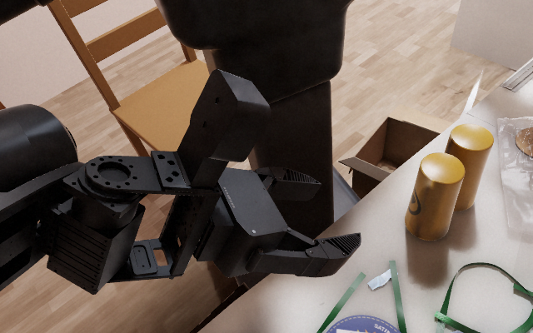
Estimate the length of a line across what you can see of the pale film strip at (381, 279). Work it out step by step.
Actual size ≈ 3.7 cm
Endpoints: (369, 287), (390, 274)
Apparent size = √((390 - 369)² + (287 - 274)²) = 25 px
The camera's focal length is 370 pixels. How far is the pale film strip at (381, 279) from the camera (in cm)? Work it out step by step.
Depth = focal length · actual size / apparent size = 370 · 3.7 / 25 = 54.8 cm
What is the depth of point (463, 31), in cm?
194.3
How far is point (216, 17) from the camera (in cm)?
46.7
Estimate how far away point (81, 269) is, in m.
0.256
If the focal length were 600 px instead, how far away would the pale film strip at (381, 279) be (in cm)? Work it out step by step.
Depth = focal length · actual size / apparent size = 600 · 3.7 / 25 = 88.8 cm
